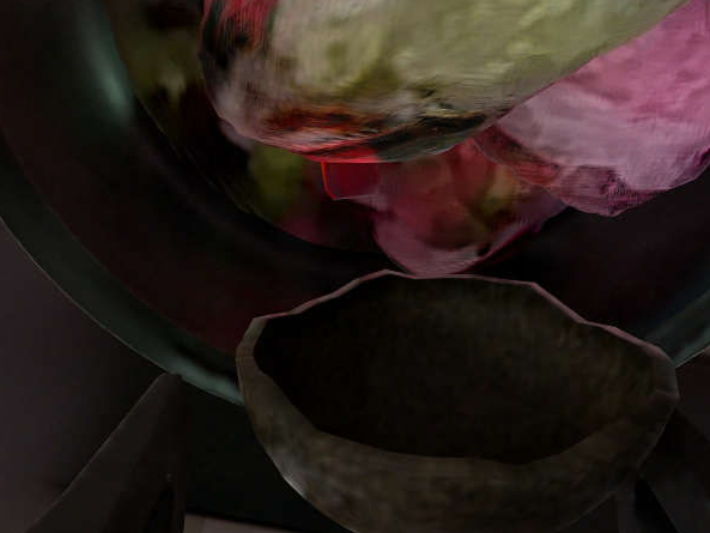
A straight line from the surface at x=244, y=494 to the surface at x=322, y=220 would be 12.0 cm long.
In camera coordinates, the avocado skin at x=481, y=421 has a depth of 15.0 cm.
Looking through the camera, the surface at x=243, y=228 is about 32.4 cm away.
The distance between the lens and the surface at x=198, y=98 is 29.0 cm.
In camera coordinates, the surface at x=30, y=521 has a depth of 19.9 cm.
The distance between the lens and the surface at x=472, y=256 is 31.1 cm.
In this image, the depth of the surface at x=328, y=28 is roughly 17.1 cm.
